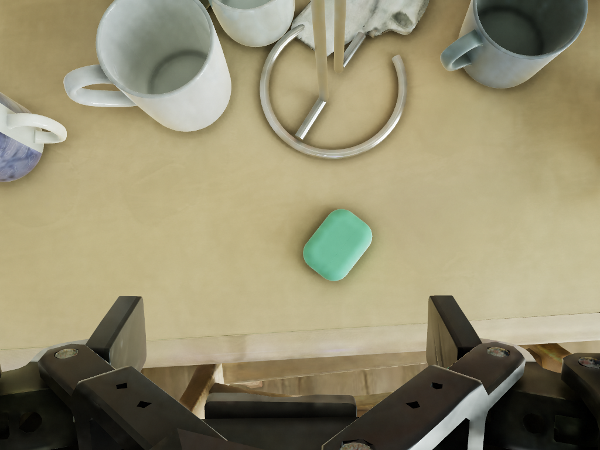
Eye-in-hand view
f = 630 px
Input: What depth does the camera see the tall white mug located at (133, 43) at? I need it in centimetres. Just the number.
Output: 52.8
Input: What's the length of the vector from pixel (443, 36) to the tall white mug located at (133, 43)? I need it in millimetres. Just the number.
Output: 279
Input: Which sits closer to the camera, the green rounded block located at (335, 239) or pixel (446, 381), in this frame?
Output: pixel (446, 381)
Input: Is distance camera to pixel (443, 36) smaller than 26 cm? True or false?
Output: false
